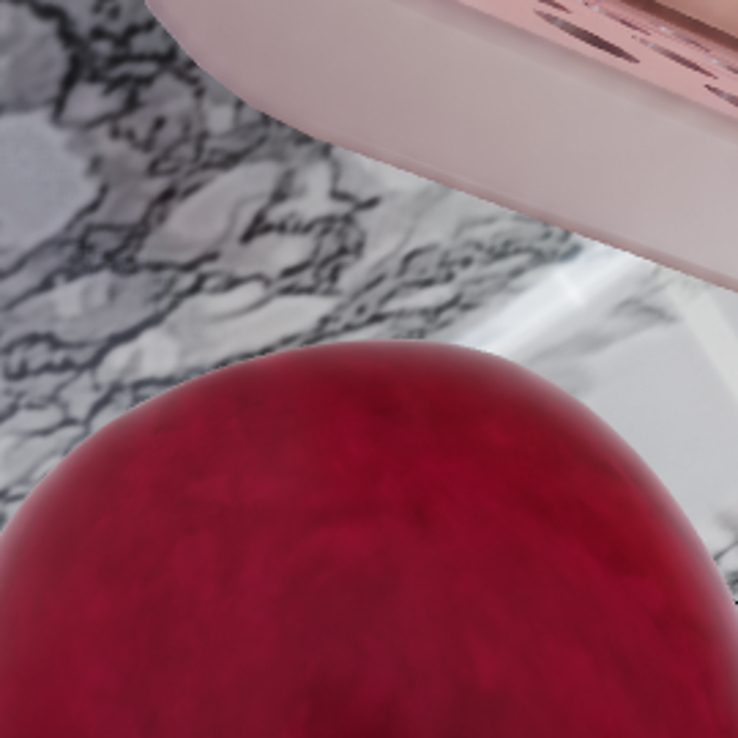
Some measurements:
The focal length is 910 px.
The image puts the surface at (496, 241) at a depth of 15.5 cm.
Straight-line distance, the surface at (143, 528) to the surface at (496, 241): 10.1 cm.
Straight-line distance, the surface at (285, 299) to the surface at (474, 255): 3.3 cm.
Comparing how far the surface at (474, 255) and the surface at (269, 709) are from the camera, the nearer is the surface at (269, 709).
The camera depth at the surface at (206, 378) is 8.0 cm.
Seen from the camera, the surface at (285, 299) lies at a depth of 15.6 cm.
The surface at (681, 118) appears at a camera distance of 5.4 cm.
